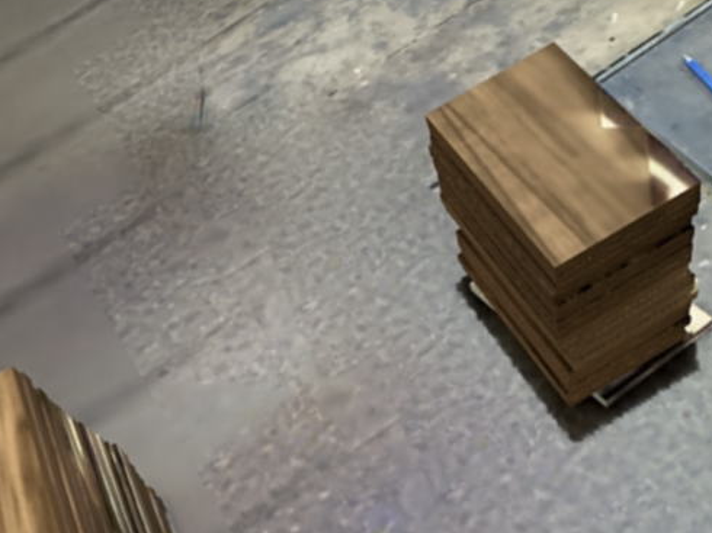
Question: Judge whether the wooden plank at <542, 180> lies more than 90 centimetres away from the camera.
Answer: no

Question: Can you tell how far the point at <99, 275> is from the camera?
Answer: 101.2 centimetres

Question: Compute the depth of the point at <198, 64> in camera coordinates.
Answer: 115.1 centimetres

